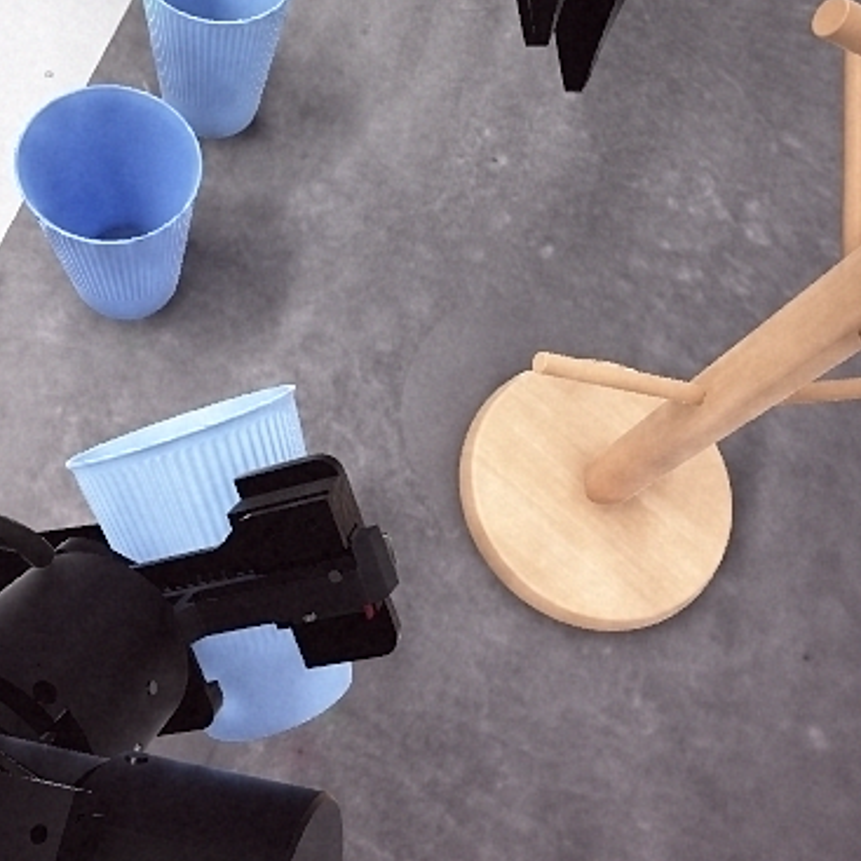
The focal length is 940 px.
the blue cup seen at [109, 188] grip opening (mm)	83
